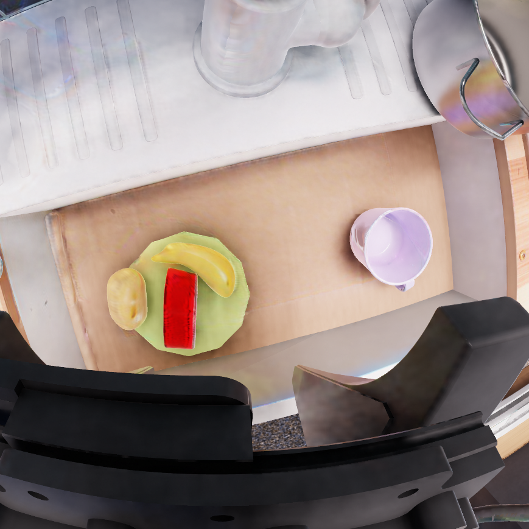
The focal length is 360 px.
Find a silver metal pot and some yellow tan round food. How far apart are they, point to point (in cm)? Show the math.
Silver metal pot: at (479, 39), depth ≈ 10.9 cm
Yellow tan round food: at (128, 292), depth ≈ 23.8 cm
Difference across the image ≈ 21.3 cm
Depth difference = 23.8 - 10.9 = 12.9 cm
Straight-line distance = sqrt(difference across the image^2 + depth difference^2) = sqrt(21.3^2 + 12.9^2) = 24.9 cm
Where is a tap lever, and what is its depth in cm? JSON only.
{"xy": [333, 0], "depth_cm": 11.3}
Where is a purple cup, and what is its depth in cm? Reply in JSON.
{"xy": [400, 233], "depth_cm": 25.5}
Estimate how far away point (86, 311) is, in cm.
26.6
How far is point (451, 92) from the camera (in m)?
0.146
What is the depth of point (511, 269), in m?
0.191
